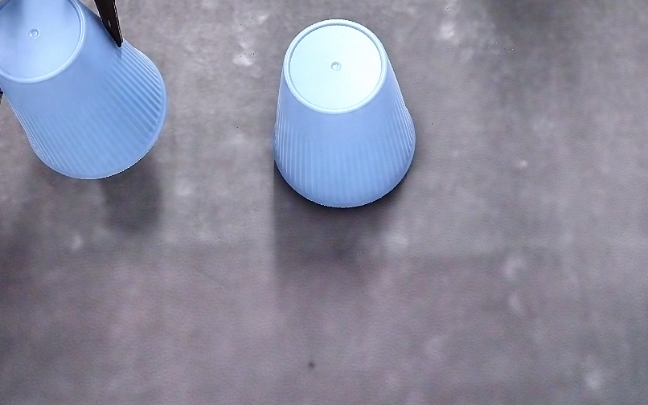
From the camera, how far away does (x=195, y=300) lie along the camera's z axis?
1.014 metres

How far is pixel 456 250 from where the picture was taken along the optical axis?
1.016m

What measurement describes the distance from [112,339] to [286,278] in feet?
0.342

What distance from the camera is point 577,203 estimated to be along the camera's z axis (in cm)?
102.2

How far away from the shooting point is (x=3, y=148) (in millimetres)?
1053

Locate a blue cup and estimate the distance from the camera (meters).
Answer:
(34, 31), 0.907 meters

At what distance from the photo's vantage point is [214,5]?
1.077m

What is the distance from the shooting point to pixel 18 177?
3.431 feet

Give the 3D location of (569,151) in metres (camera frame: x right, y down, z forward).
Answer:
(0.142, -0.029, 1.033)

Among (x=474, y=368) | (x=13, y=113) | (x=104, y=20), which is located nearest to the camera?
(x=104, y=20)

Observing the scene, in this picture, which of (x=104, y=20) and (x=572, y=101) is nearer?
(x=104, y=20)

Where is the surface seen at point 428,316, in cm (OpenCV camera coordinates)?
(5.9, 6.4, 100.4)

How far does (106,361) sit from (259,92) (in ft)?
0.603

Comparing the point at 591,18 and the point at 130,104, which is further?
the point at 591,18

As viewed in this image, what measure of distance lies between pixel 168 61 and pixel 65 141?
133mm

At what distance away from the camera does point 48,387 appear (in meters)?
1.001

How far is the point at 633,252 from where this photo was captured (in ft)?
3.314

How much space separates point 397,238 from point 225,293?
103mm
